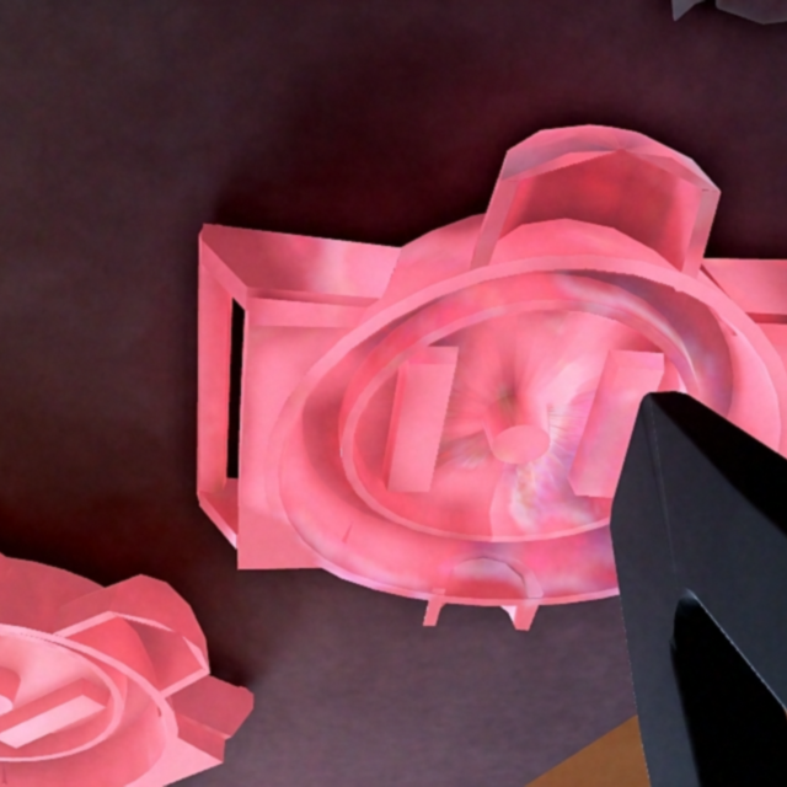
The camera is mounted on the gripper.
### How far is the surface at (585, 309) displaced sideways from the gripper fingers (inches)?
About 1.3 inches right, I think.

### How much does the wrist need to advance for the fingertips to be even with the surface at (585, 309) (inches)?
Approx. 0.5 inches.

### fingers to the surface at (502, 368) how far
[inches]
Around 1.3 inches to the surface at (502, 368).

